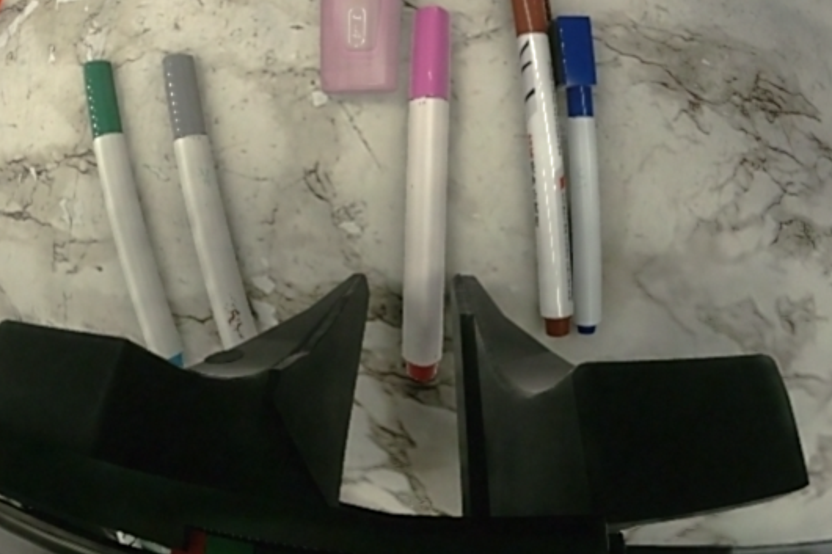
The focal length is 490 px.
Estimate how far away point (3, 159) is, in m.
0.159
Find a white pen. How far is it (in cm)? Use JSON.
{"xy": [427, 140], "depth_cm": 14.9}
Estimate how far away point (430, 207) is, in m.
0.152
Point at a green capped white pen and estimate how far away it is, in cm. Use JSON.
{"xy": [132, 236], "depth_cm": 15.6}
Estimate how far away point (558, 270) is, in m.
0.157
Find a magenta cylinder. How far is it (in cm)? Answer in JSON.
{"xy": [421, 79], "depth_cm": 14.7}
